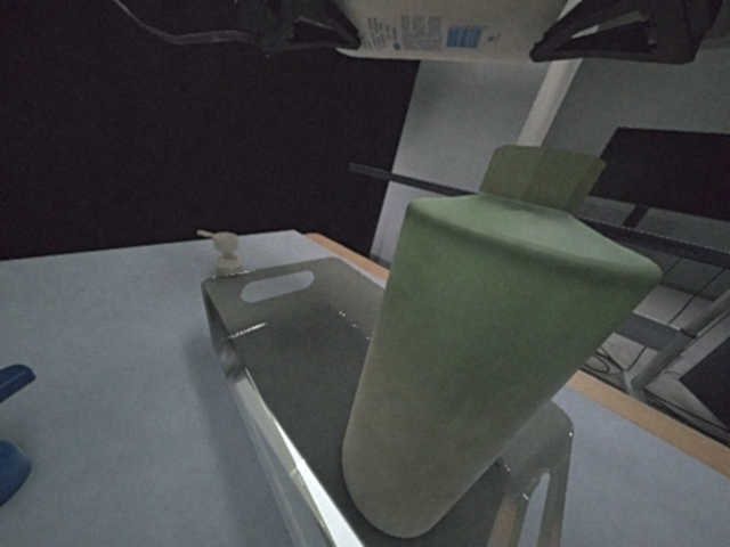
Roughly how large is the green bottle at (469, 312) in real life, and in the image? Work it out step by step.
Physical span: about 18.0 cm
Opposite edges: (342, 450), (605, 166)
Span in pixels = sqrt((605 - 342)^2 + (450 - 166)^2) = 387 px
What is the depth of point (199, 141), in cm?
93.6
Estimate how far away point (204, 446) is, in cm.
15.1
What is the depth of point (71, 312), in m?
0.224
